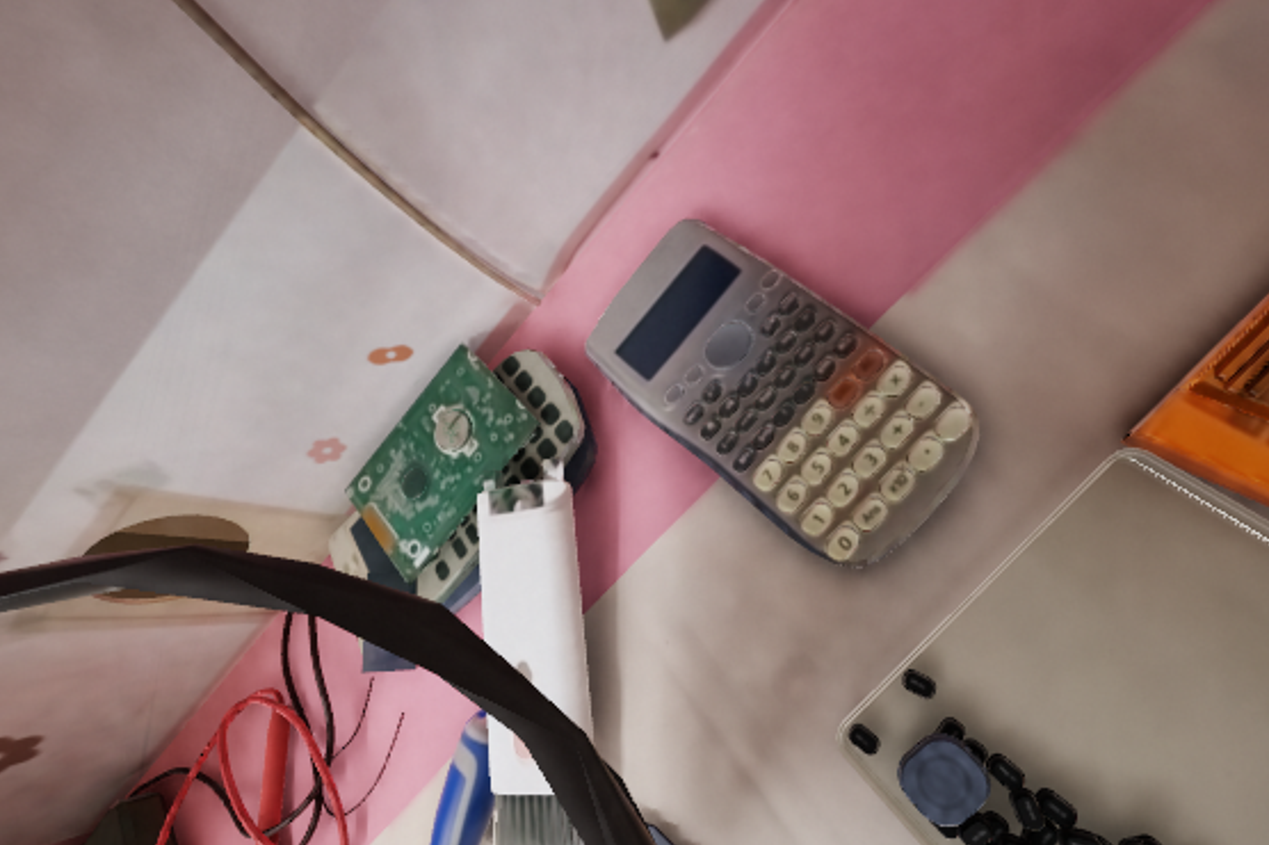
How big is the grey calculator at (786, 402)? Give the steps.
Actual size: about 15.6 cm
Endpoints: (625, 284), (933, 509)
Apparent size = sqrt((933 - 625)^2 + (509 - 284)^2) = 381 px
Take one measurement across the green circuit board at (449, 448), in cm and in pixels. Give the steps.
Actual size: about 9.5 cm
Endpoints: (377, 540), (501, 383)
Apparent size = sqrt((501 - 377)^2 + (540 - 383)^2) = 200 px
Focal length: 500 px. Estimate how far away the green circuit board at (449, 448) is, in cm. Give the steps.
Depth = focal length * actual size / apparent size = 500 * 9.5 / 200 = 23.8 cm
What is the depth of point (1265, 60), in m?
0.16
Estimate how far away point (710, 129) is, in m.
0.25
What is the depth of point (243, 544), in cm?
64.4
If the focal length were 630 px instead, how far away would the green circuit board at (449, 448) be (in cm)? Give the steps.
Depth = focal length * actual size / apparent size = 630 * 9.5 / 200 = 29.9 cm
